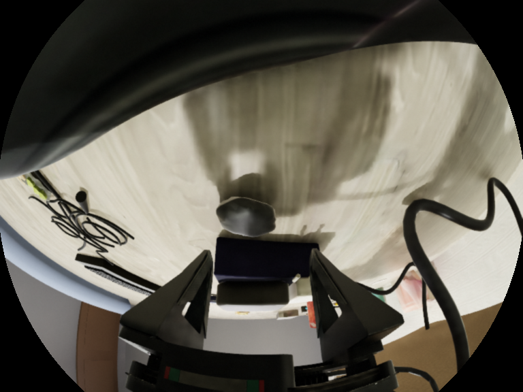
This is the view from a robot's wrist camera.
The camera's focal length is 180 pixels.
**Question:** Left or right: which way must the jaws travel to line up with the black keyboard at (124, 275)?
Options: right | left
**Answer:** left

**Question:** Left or right: which way must the jaws travel to line up with the dark grey rounded box at (274, 297)?
Options: left | right
**Answer:** right

**Question:** Left or right: which way must the jaws travel to line up with the spot at pixel (429, 209)?
Options: right | left
**Answer:** right

